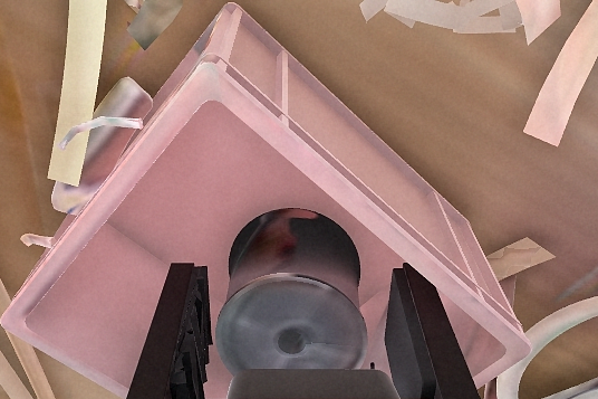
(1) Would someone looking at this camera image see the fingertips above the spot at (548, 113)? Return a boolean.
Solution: False
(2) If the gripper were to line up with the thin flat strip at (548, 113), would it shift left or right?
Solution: right
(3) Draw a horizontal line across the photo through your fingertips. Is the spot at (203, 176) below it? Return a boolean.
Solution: False
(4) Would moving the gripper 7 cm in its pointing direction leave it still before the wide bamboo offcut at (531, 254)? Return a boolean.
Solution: False
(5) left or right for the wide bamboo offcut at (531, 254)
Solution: right
